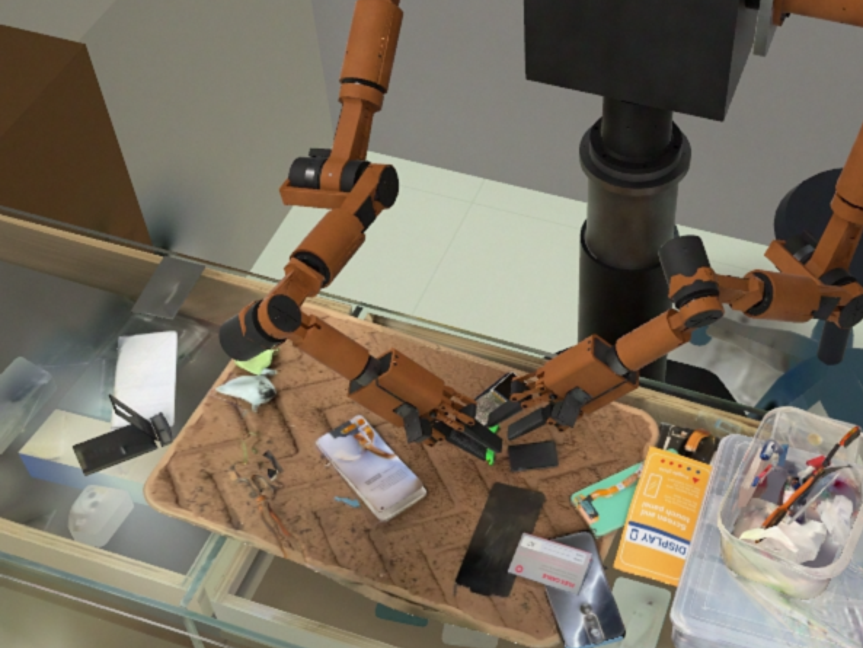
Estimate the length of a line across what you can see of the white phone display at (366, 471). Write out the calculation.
Physical span: about 7.4 cm
Endpoints: (350, 485), (391, 451)
Span in the image = sqrt((391 - 350)^2 + (485 - 451)^2) = 53 px
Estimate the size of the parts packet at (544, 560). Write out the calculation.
Physical span: about 9.4 cm
Endpoints: (516, 551), (585, 574)
Span in the image = sqrt((585 - 516)^2 + (574 - 551)^2) = 73 px
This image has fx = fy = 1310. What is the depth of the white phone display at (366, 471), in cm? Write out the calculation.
Depth = focal length * physical span / span in the image = 1310 * 7.4 / 53 = 182.9 cm
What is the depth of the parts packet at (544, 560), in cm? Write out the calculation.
Depth = focal length * physical span / span in the image = 1310 * 9.4 / 73 = 168.7 cm
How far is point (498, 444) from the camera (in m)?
1.667
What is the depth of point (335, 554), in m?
1.717
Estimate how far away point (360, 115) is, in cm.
175.1
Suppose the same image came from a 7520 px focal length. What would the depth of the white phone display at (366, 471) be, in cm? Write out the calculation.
Depth = focal length * physical span / span in the image = 7520 * 7.4 / 53 = 1050.0 cm
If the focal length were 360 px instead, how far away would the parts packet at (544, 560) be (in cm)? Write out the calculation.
Depth = focal length * physical span / span in the image = 360 * 9.4 / 73 = 46.4 cm
